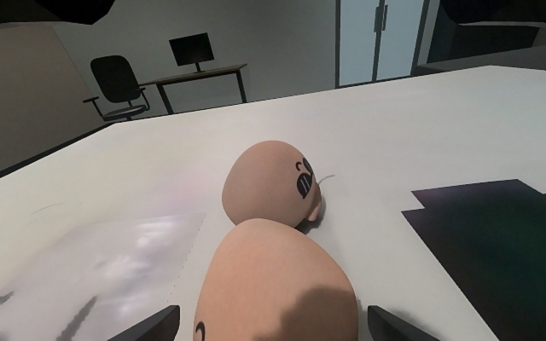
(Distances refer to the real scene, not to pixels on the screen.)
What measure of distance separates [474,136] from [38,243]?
1.901ft

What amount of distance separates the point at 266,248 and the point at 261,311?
0.070 ft

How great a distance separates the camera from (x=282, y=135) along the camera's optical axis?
0.402 m

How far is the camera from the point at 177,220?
0.232m

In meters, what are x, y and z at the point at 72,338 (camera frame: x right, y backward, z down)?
(-0.142, -0.142, 0.119)

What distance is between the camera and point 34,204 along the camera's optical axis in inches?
12.51

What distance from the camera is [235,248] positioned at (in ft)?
0.292

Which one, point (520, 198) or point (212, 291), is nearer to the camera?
point (212, 291)

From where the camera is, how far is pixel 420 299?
0.426ft

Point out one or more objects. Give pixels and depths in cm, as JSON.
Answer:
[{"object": "rounded peach-colored toy", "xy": [265, 186], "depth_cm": 15.1}]

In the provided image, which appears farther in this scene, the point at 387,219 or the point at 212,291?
the point at 387,219

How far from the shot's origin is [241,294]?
0.074 meters

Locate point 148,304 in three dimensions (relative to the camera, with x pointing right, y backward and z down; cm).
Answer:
(-9.5, -15.4, 10.3)

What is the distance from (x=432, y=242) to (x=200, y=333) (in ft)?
0.580

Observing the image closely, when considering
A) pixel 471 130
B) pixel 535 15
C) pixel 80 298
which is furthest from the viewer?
pixel 471 130

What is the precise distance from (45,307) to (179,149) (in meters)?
0.301

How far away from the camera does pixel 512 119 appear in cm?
31.1

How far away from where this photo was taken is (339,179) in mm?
251
